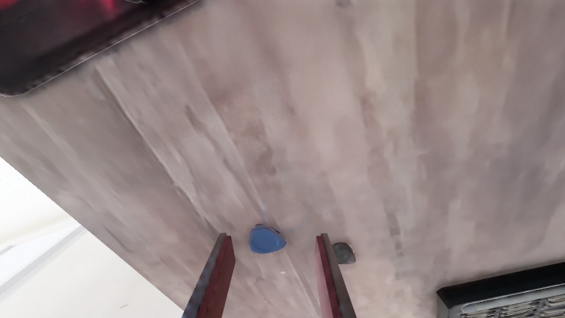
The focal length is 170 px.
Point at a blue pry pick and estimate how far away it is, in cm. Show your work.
Pixel: (259, 234)
Edge pixels: (248, 238), (286, 238)
Apparent size = 286 - 248 = 38 px
Real size: about 2.8 cm
Distance = focal length * real size / apparent size = 170 * 2.8 / 38 = 12.5 cm
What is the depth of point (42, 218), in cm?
108.9
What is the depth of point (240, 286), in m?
0.16
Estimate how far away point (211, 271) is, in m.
0.08
